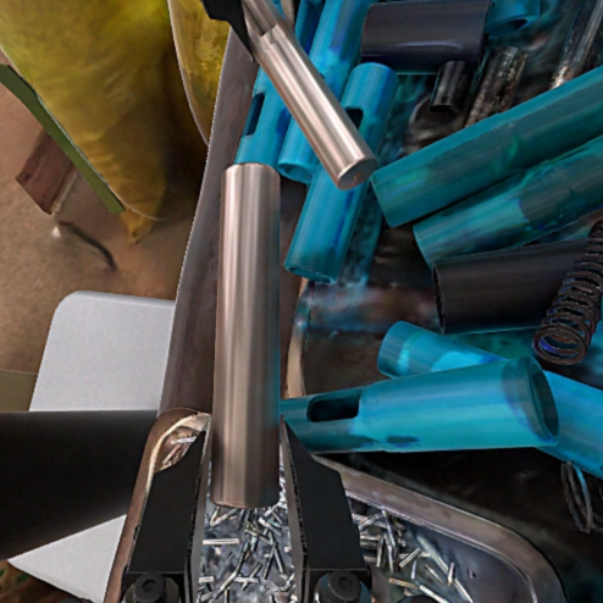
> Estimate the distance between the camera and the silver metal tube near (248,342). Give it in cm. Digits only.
13.1
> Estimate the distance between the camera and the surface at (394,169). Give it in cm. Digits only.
21.1
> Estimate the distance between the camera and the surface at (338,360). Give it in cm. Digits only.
23.3
